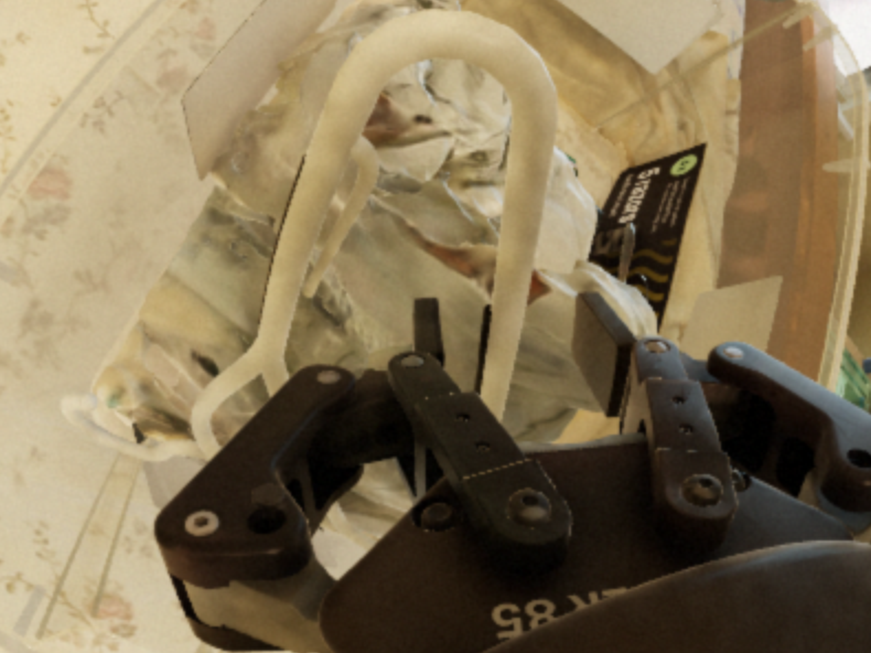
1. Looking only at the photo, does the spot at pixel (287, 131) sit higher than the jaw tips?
Yes.
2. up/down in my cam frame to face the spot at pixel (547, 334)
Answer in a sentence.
Head down to aim at the spot at pixel (547, 334).
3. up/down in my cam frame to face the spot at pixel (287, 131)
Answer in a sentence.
Head up to aim at the spot at pixel (287, 131).
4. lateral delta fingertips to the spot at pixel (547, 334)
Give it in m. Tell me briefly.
Looks like 0.025 m to the right.
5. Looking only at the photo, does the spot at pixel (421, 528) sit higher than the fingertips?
No.
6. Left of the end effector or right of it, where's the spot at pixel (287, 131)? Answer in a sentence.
It's left for the spot at pixel (287, 131).
